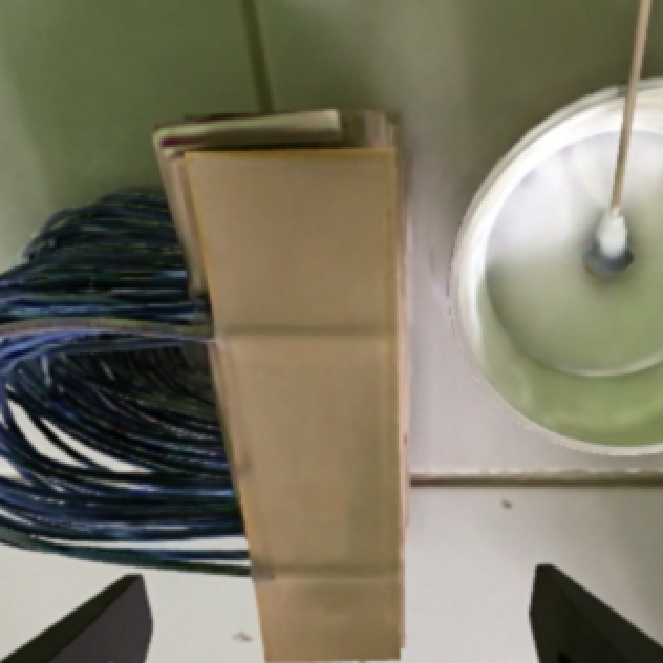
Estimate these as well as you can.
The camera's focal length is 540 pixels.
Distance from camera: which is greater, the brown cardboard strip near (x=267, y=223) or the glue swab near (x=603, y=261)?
That would be the glue swab.
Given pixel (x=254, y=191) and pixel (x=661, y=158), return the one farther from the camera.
It would be pixel (x=661, y=158).
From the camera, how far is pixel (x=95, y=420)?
Estimated at 23.2 centimeters.
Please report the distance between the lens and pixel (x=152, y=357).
It's about 24.6 centimeters away.
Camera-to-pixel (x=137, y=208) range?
Pixel (x=137, y=208) sits about 20.5 centimeters away.
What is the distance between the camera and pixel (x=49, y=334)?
Its depth is about 17.1 centimeters.
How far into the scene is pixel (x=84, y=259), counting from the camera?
Roughly 17.9 centimeters.
